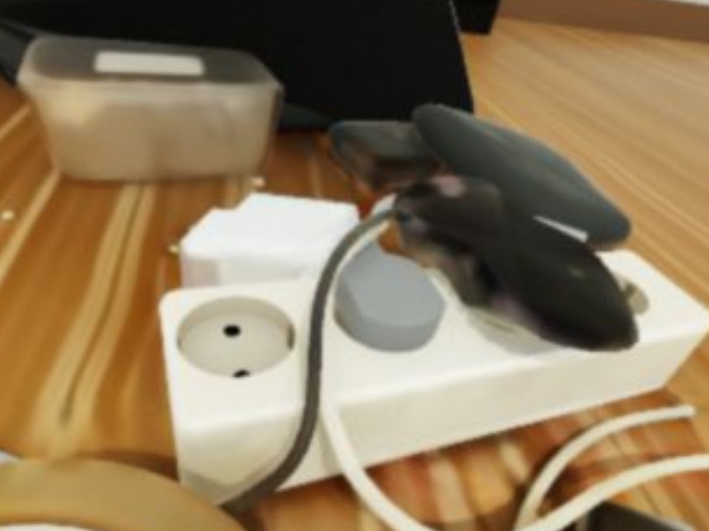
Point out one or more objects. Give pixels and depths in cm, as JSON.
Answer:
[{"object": "translucent plastic container", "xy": [103, 96], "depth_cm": 24.1}, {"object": "grey plug", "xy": [378, 299], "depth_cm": 14.3}, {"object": "black power adapter plug", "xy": [479, 250], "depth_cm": 15.4}]

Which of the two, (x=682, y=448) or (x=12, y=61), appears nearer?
(x=682, y=448)

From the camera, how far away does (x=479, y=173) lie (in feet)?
0.92

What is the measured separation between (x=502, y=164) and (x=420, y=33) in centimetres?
15.3

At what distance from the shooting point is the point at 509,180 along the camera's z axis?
26.9cm

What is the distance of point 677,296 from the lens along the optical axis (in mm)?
194

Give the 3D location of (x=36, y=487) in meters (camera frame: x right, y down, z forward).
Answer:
(-0.058, 0.041, 0.087)

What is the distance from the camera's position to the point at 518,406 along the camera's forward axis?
16.7 cm

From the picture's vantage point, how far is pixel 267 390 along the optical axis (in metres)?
0.12

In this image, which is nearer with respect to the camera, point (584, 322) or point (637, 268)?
point (584, 322)

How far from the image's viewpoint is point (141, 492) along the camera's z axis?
0.09m

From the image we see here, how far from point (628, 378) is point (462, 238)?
0.09m

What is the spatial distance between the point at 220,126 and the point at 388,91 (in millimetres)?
154

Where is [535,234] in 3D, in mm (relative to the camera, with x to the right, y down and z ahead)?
(62, -11, 169)

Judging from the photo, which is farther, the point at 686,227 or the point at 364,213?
the point at 686,227

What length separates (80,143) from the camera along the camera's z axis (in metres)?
0.25

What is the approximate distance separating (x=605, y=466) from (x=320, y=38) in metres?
0.34

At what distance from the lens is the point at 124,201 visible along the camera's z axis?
0.827ft
